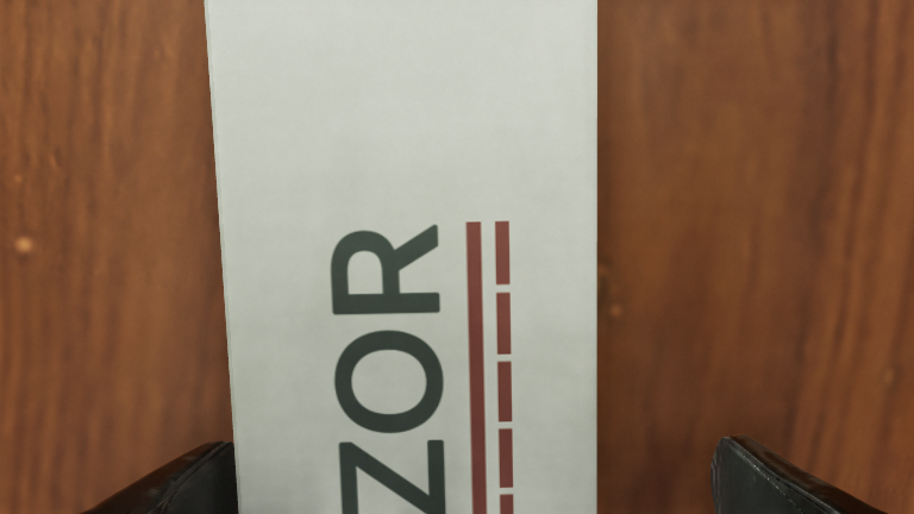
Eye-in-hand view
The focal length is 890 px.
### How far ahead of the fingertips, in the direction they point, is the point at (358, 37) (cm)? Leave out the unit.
2.8

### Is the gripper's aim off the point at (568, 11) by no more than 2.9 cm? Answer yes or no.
no

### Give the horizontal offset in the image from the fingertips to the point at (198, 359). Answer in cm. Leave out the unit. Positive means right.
-5.2

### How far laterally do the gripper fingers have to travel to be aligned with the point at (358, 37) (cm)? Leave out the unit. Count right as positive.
-1.7

